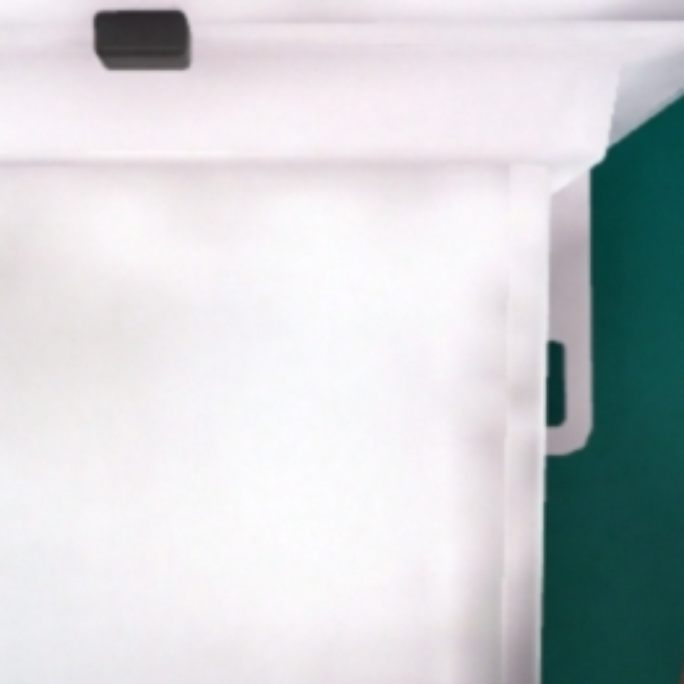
> need to line up on point 22,141, how much each way
Answer in inches. Digits only. Count right and up as positive.
[-0.5, 1.8]
> need to line up on point 461,204, how much each way
Answer in inches. Digits only. Count right and up as positive.
[0.7, 1.5]
> Check whether point 219,318 sits less than 3 inches away from the jaw tips. Write 1 for yes and 0 for no.
1
